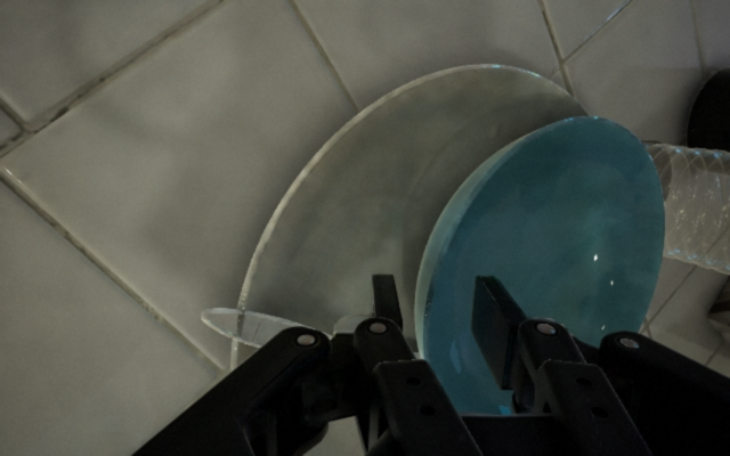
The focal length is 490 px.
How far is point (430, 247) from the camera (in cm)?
18.1
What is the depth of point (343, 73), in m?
0.195
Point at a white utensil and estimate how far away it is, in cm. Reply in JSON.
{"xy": [252, 334], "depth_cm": 16.7}
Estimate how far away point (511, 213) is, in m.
0.239
